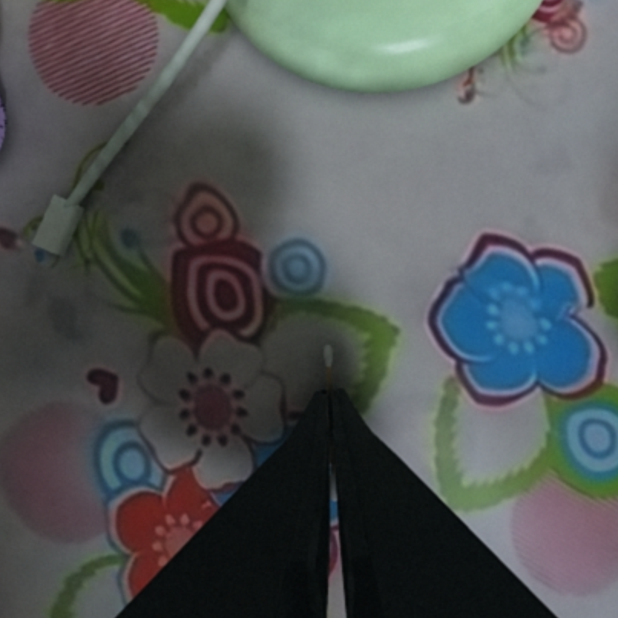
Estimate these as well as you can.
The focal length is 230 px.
<question>distance from the spot at (502,298) to the spot at (301,356), in cm? Reply in plain English.</question>
<answer>The spot at (502,298) and the spot at (301,356) sit about 10.0 centimetres from each other.</answer>
<question>is the spot at (502,298) closer than 5 centimetres to the camera</question>
<answer>no</answer>
<question>What is the true 3D distance from the spot at (262,499) to the spot at (456,123), in cm? Reply in plain English.</question>
<answer>A straight line from the spot at (262,499) to the spot at (456,123) would be 16.6 centimetres long.</answer>
<question>From the viewpoint of this shot, is the spot at (28,402) under 5 centimetres away?</question>
<answer>no</answer>
<question>What distance is the spot at (456,123) from the camera at, in cm? Reply in plain English.</question>
<answer>The camera's distance to the spot at (456,123) comes out to 11.6 centimetres.</answer>
<question>Compute the depth of the spot at (262,499) in camera coordinates. Report lengths in cm. Reply in plain English.</question>
<answer>Along the camera's viewing axis, the spot at (262,499) is 3.8 centimetres out.</answer>
<question>What is the distance between the camera and the spot at (9,447), in cm? Reply in plain English.</question>
<answer>As far as I can tell, the spot at (9,447) is 11.6 centimetres from the camera.</answer>
<question>How far away does the spot at (301,356) sit from the point where this was shot, in cm? Reply in plain English.</question>
<answer>In this image, the depth of the spot at (301,356) is roughly 10.8 centimetres.</answer>
